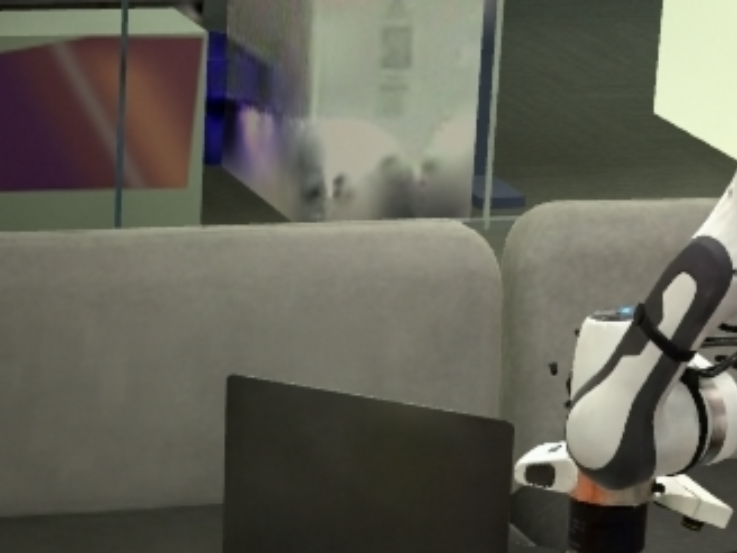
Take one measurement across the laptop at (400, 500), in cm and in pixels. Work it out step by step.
Physical span ≈ 35.9 cm
Edges: (225, 471), (509, 519)
Span in the image = sqrt((509 - 225)^2 + (519 - 471)^2) = 288 px
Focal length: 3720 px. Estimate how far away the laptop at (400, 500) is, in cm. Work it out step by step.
Depth = focal length * physical span / span in the image = 3720 * 35.9 / 288 = 463.7 cm
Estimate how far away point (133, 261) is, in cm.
460.5
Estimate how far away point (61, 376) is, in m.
4.587
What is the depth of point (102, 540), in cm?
455.6
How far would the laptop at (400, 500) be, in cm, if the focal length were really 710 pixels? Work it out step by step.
Depth = focal length * physical span / span in the image = 710 * 35.9 / 288 = 88.5 cm
